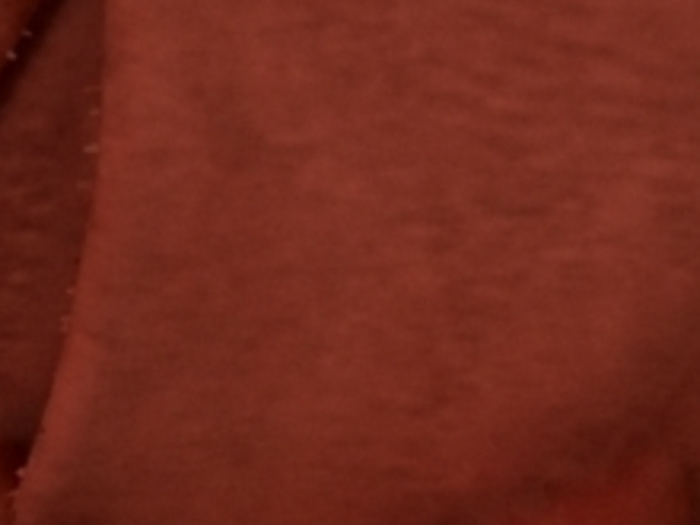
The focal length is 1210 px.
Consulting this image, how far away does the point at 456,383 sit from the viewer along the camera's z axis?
0.311ft

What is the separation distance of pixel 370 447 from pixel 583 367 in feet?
0.057

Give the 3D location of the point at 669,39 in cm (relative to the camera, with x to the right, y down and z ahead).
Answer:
(2.1, -1.5, 8.1)

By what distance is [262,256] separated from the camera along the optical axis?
8.8 centimetres

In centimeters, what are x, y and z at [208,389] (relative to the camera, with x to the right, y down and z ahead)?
(-1.1, 0.9, 9.1)

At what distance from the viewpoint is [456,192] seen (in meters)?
0.086

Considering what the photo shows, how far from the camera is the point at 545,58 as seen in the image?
81 mm

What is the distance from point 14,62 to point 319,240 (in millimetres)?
26

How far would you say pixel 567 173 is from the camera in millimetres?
86

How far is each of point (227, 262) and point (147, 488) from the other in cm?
2.0

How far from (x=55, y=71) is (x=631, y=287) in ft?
0.146

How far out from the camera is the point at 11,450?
0.097 meters

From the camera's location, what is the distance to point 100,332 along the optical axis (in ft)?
0.289

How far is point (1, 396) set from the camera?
0.320 ft

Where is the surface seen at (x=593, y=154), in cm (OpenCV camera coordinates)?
(1.7, -0.8, 8.5)

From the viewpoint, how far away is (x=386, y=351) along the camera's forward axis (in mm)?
93
